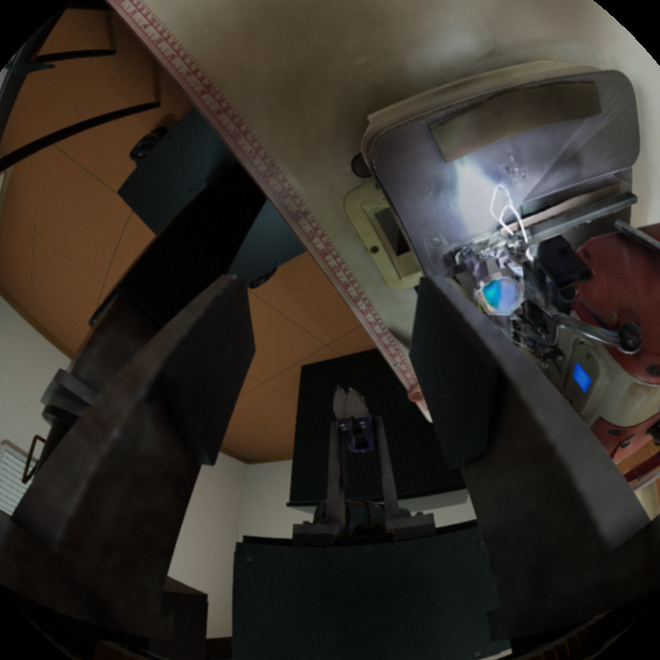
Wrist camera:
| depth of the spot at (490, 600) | 3.4 inches. |
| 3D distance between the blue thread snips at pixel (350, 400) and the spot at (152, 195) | 35.4 inches. |
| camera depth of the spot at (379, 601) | 3.9 inches. |
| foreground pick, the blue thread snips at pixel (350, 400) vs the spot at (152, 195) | The blue thread snips at pixel (350, 400). |
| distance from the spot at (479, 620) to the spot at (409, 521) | 2.9 inches. |
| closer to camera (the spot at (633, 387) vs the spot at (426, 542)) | The spot at (633, 387). |
